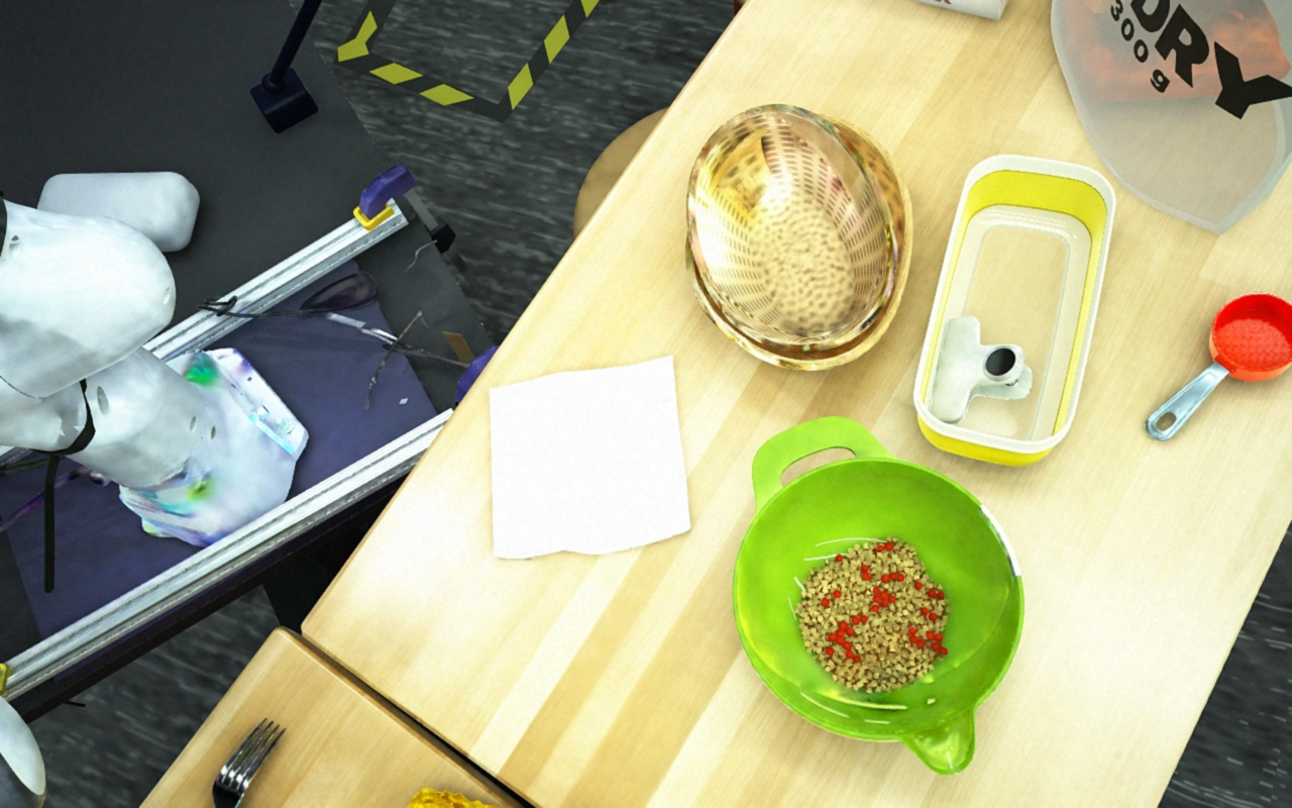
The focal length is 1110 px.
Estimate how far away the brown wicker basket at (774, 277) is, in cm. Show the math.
Real size ~ 15.2 cm
Edges: (697, 266), (882, 191)
Size in the image = sqrt((882 - 697)**2 + (266 - 191)**2) = 200 px
Depth = focal length * real size / size in the image = 1110 * 15.2 / 200 = 84.4 cm
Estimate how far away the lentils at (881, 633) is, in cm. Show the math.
Real size ~ 10.1 cm
Edges: (844, 556), (907, 687)
Size in the image = sqrt((907 - 844)**2 + (687 - 556)**2) = 145 px
Depth = focal length * real size / size in the image = 1110 * 10.1 / 145 = 77.3 cm
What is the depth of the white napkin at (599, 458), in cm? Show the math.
Real size ~ 15.6 cm
Edges: (491, 470), (682, 449)
Size in the image = sqrt((682 - 491)**2 + (470 - 449)**2) = 192 px
Depth = focal length * real size / size in the image = 1110 * 15.6 / 192 = 90.2 cm
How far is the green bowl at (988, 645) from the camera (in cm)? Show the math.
Real size ~ 19.1 cm
Edges: (744, 535), (1017, 648)
Size in the image = sqrt((1017 - 744)**2 + (648 - 535)**2) = 295 px
Depth = focal length * real size / size in the image = 1110 * 19.1 / 295 = 71.9 cm
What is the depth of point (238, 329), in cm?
121.5
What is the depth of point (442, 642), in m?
0.851
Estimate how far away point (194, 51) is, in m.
1.418
